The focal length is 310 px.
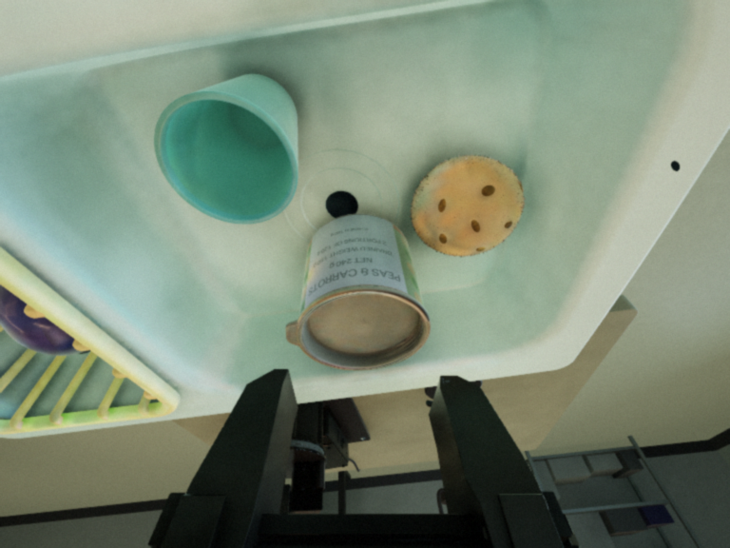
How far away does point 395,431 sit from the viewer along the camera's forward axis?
1.727 ft

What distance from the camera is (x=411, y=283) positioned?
14.4cm

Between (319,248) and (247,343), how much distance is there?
98 millimetres

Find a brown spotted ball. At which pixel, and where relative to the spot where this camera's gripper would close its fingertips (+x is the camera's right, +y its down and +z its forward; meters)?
(467, 225), offset (0.048, -0.063, 0.033)

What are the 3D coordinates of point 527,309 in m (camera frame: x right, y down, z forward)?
(0.095, 0.021, 0.180)

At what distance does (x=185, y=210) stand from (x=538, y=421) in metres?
0.618

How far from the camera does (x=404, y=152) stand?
0.151 m

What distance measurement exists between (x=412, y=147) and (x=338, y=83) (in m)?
0.044

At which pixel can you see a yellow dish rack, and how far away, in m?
[48,300], 0.117 m

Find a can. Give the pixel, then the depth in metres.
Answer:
(381, 254), 0.146 metres

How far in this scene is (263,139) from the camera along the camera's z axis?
14.0 centimetres

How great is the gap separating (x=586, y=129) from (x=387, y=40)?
8.3 centimetres

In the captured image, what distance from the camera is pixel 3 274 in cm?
10.5

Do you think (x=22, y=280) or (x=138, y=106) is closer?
(x=22, y=280)

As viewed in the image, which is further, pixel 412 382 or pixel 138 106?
pixel 412 382

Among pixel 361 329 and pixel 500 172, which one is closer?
pixel 500 172

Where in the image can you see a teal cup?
(217,170)

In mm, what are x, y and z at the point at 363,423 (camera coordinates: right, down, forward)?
(-2, 233, 478)

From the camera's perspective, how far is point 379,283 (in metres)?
0.130

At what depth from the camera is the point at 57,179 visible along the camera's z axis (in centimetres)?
11.6

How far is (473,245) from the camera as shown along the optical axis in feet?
0.496
